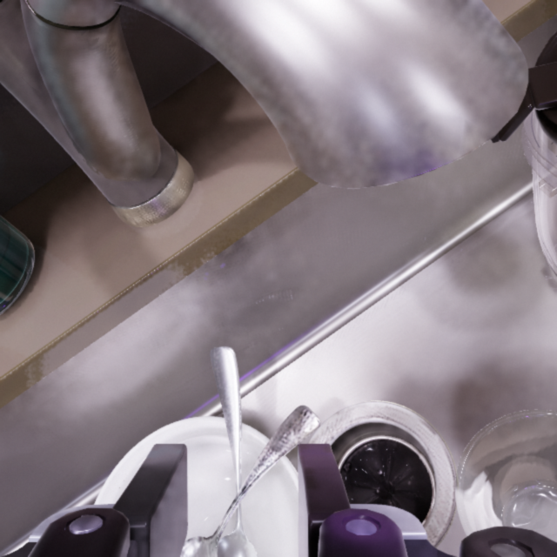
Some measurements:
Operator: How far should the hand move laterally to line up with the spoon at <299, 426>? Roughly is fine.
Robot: Best guess: 2 centimetres right.
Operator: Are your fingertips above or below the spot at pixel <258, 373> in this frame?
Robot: The fingertips appear below the spot at pixel <258, 373> in the frame.
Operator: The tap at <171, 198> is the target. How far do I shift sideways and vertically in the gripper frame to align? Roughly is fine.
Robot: The gripper should go 6 centimetres left and 9 centimetres up.
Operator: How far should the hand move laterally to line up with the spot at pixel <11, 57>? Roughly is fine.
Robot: Best guess: 11 centimetres left.
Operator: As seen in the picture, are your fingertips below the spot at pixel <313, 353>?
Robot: Yes.
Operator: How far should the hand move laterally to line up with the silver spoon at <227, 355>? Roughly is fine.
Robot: Best guess: 3 centimetres left.
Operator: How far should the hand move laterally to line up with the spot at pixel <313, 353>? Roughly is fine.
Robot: Best guess: 4 centimetres right.
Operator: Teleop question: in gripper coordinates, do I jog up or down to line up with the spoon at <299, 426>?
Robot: In the gripper's own frame, pointing straight at the spoon at <299, 426> requires the gripper to move down.
